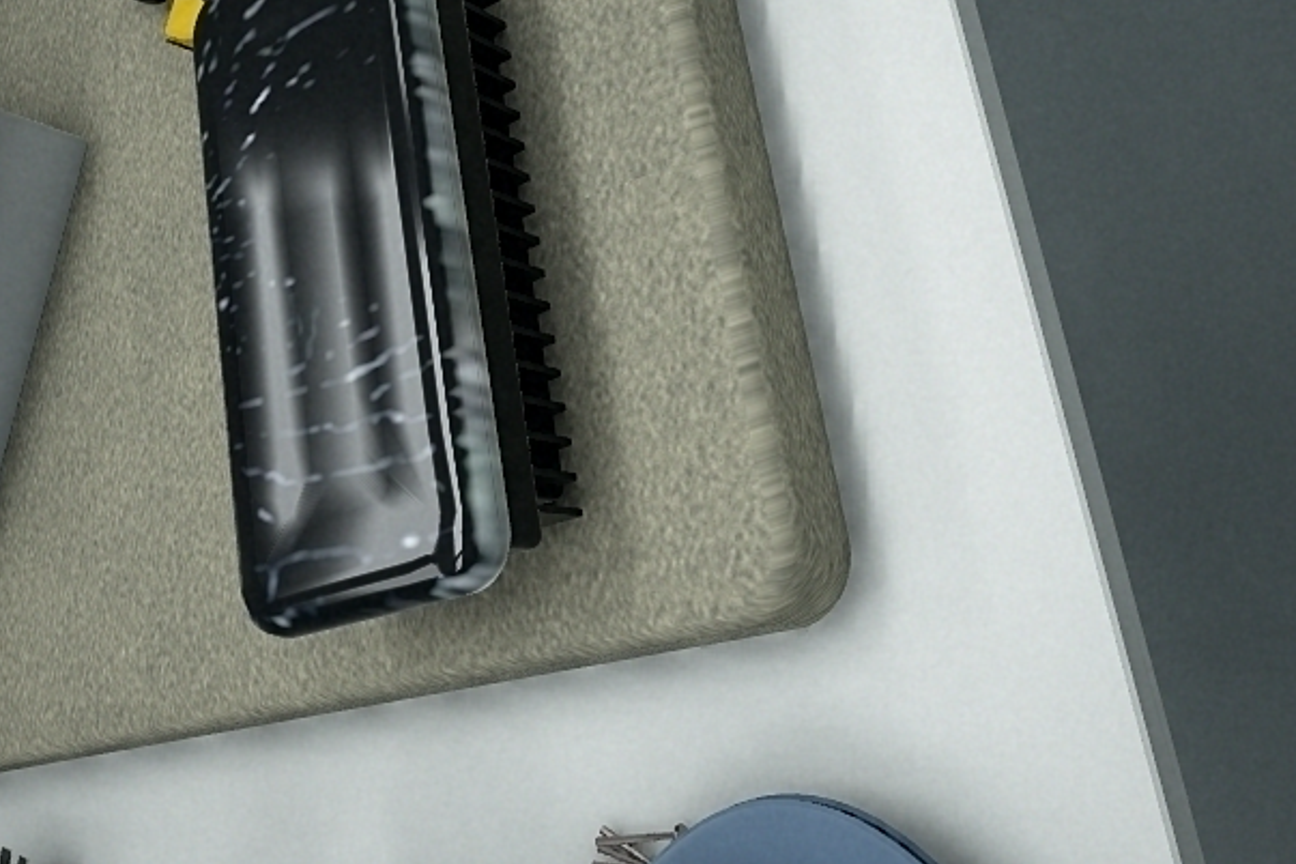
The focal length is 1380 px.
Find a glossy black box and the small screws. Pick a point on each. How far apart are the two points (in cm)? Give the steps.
Glossy black box: at (398, 188), depth: about 39.7 cm
Small screws: at (607, 841), depth: about 44.8 cm
Offset in the image plane: about 21.3 cm
Depth offset = 44.8 - 39.7 = 5.1 cm
Straight-line distance = sqrt(offset in the image plane^2 + depth offset^2) = sqrt(21.3^2 + 5.1^2) = 21.9 cm
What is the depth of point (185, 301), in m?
0.550
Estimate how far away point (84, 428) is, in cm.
58.1
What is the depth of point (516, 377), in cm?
40.3
